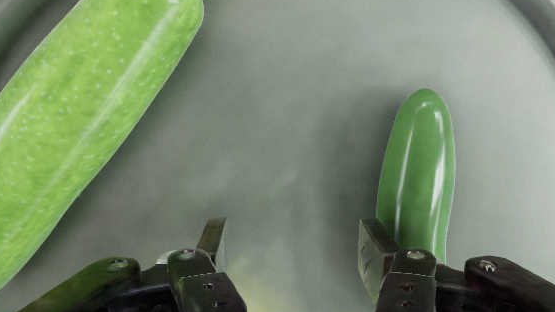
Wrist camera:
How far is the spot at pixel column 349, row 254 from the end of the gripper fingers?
Distance is 3.9 centimetres.
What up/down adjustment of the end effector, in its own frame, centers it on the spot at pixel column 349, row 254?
Go 1.7 centimetres down.
